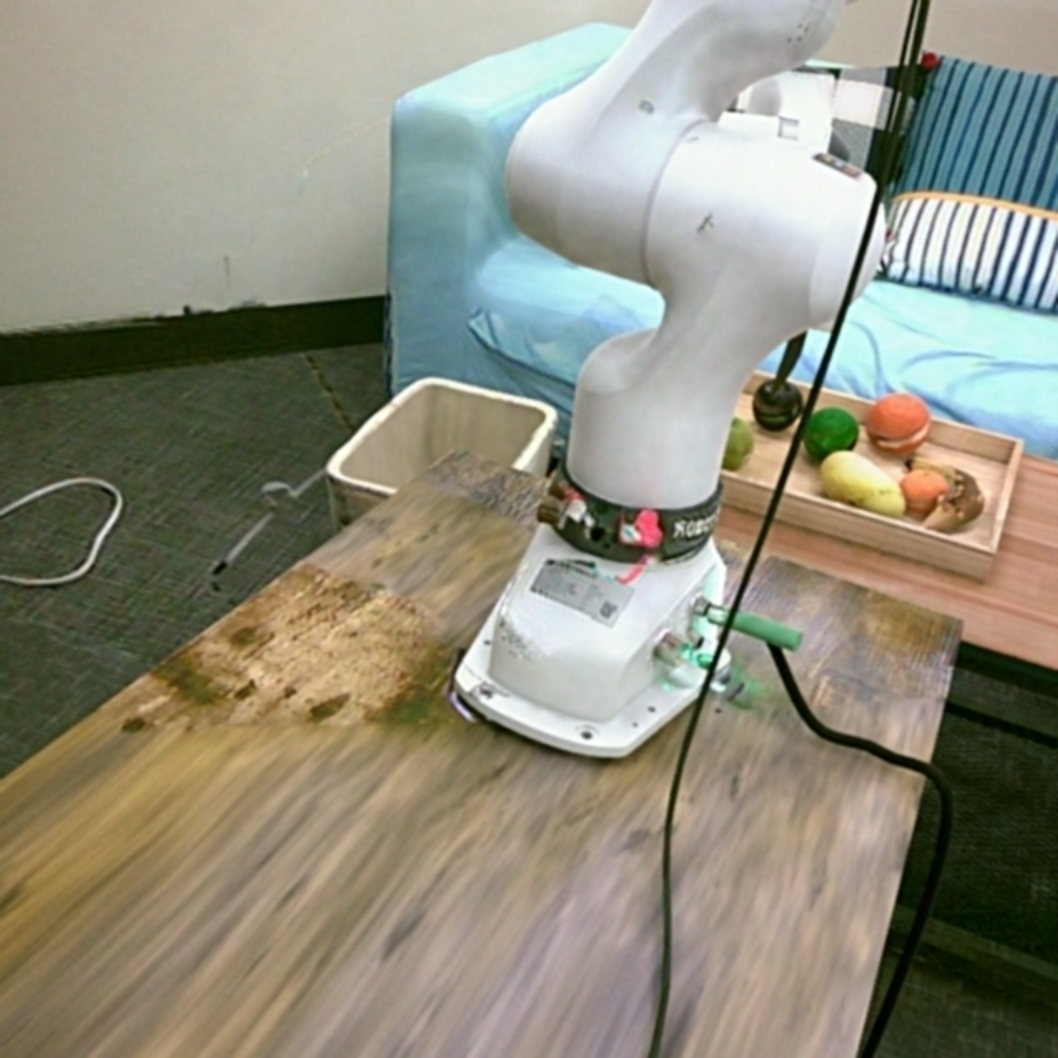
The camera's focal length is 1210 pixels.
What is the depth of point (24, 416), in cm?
234.6
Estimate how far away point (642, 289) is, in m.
1.91
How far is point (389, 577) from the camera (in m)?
0.99
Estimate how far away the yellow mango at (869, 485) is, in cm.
133.5
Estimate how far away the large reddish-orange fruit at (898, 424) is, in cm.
139.6
